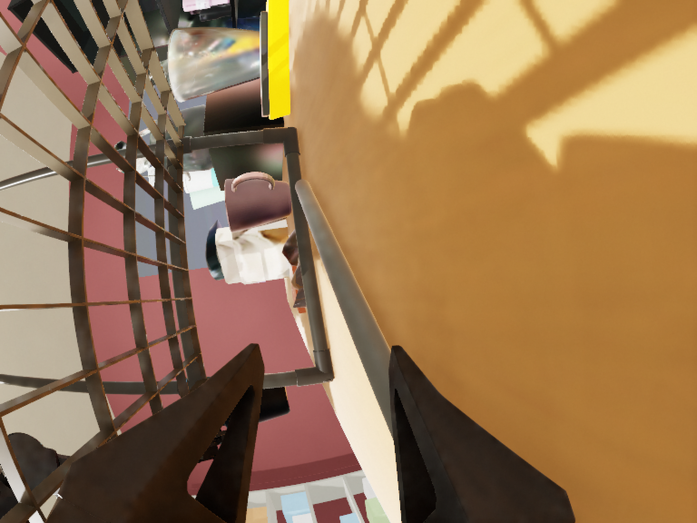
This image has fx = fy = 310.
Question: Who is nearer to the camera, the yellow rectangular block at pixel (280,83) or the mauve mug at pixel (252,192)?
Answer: The yellow rectangular block is closest.

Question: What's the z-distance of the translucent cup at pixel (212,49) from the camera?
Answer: Somewhere near 0.343m.

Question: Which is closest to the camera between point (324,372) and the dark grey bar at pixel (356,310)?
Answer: That's the dark grey bar at pixel (356,310).

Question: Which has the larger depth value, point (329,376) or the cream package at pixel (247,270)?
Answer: The cream package at pixel (247,270) lies farther out.

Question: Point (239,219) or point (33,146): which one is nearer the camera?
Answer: That's point (33,146).

